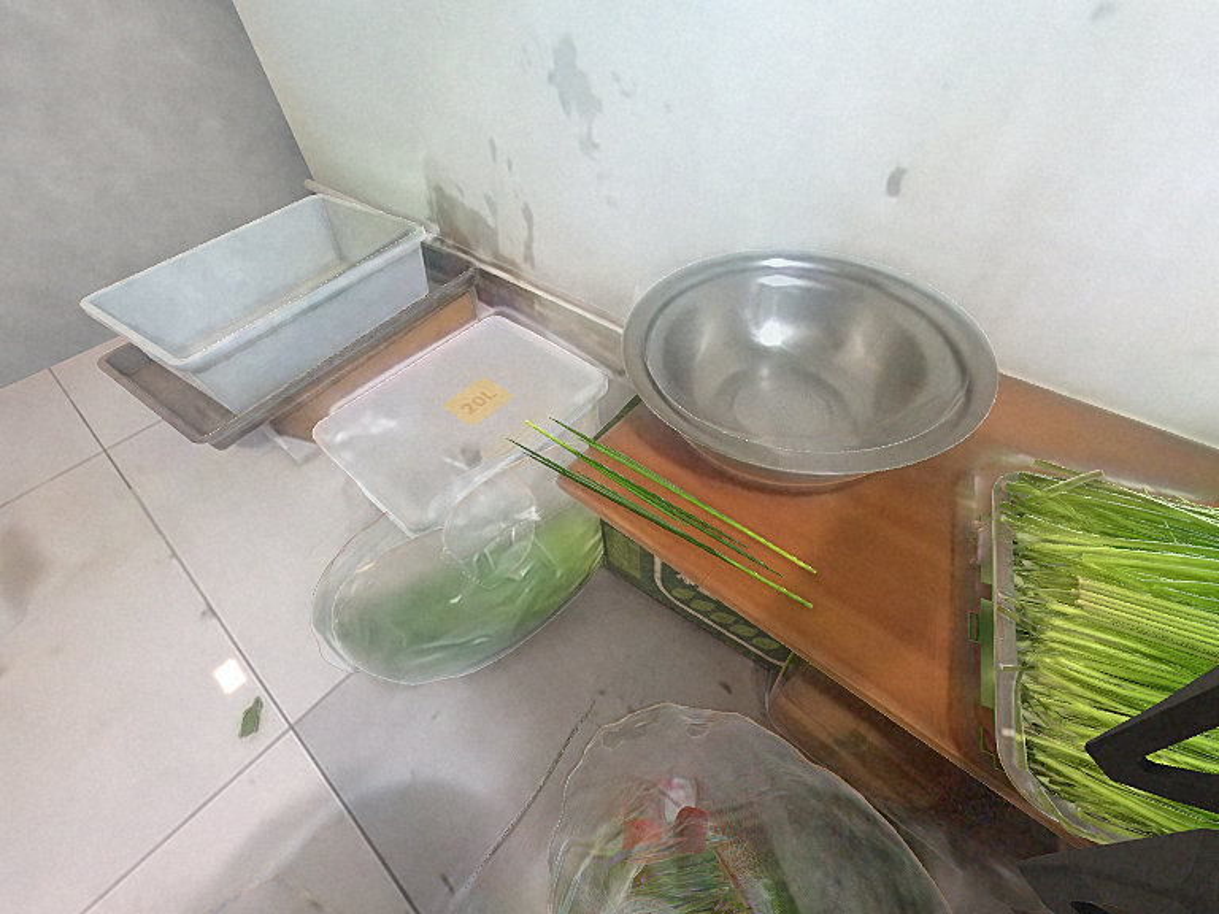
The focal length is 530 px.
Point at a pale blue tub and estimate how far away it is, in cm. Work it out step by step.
Position in the image: (226, 345)
Edge pixels: (153, 360), (425, 237)
Size in pixels = sqrt((425 - 153)**2 + (360 - 237)**2) = 299 px
Physical size ~ 48.7 cm
Depth = focal length * physical size / size in pixels = 530 * 48.7 / 299 = 86.3 cm
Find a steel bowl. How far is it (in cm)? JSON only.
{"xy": [743, 349], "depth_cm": 65.7}
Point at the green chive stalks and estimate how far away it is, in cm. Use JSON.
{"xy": [638, 491], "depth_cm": 52.3}
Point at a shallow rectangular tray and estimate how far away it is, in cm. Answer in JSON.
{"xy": [216, 419], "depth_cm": 91.1}
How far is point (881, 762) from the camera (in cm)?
52.9
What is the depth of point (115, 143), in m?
1.195
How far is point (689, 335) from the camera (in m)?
0.634
